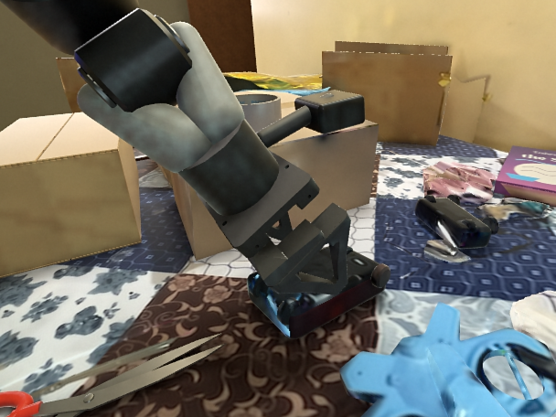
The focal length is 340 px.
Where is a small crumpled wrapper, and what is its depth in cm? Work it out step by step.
Location: (521, 207)
Edge pixels: (477, 214), (543, 203)
Span in the image = √((543 − 477)² + (214 − 203)²) = 67 px
Physical span ≈ 10.0 cm
Depth = focal length × physical span ÷ span in the image = 340 × 10.0 ÷ 67 = 50.7 cm
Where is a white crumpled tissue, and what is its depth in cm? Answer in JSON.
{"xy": [548, 322], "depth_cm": 28.1}
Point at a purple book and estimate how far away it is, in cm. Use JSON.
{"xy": [550, 182], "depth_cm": 52.2}
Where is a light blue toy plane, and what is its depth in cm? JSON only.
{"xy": [430, 400], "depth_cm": 20.6}
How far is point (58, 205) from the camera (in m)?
0.383
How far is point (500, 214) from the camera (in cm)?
46.9
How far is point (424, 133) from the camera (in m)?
0.765
